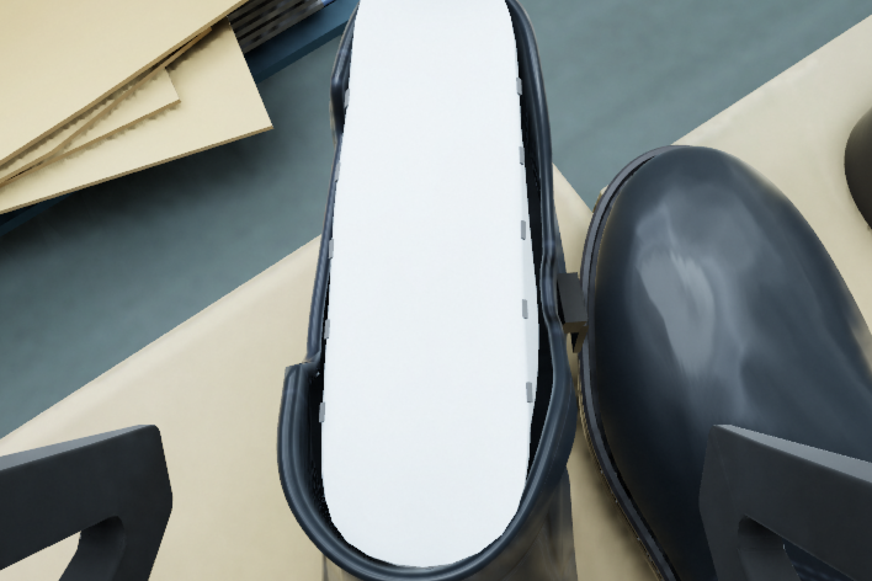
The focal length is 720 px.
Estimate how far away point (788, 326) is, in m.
0.202
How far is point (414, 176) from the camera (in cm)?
11.2
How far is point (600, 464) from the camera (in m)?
0.237
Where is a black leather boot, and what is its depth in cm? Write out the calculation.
Position in the image: (439, 148)
Edges: (277, 428), (576, 405)
Apparent span = sqrt((576 - 277)^2 + (428 - 405)^2) = 300 px
Real span: about 4.3 cm
Depth = focal length * real span / apparent span = 720 * 4.3 / 300 = 10.3 cm
